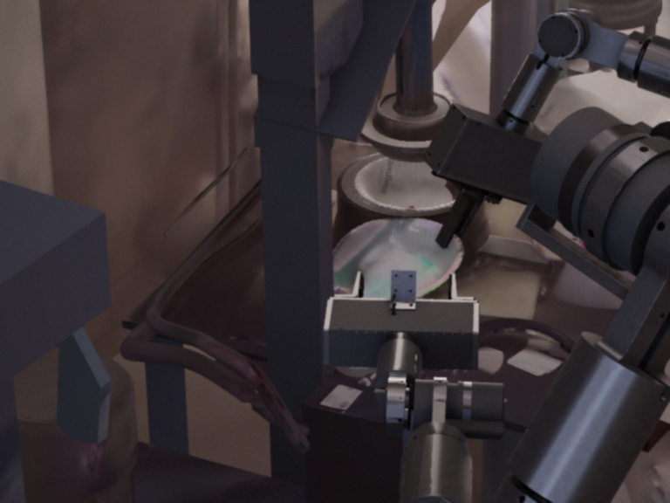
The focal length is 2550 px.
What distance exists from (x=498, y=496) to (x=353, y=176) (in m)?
1.24

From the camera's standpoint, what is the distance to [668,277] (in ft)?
7.23

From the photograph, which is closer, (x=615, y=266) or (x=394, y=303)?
(x=615, y=266)

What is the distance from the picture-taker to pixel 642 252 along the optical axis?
2.23m

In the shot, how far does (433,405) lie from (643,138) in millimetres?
408

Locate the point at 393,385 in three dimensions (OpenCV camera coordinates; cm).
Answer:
(5.9, 13.5, 256.0)

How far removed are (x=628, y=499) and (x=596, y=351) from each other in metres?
1.03

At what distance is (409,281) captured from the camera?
275.1cm

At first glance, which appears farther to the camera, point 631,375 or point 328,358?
point 328,358

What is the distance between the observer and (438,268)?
128.15 inches

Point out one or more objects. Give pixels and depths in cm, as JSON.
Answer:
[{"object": "hose", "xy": [535, 327], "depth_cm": 324.9}]

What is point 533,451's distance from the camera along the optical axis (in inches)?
88.34

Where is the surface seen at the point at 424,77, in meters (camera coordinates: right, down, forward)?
(0.117, -0.228, 3.341)

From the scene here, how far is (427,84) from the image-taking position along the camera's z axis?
10.989 ft

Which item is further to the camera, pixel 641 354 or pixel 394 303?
pixel 394 303

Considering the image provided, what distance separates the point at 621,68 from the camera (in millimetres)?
3171

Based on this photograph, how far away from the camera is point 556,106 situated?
3.66 meters

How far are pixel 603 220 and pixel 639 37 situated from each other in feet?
3.22
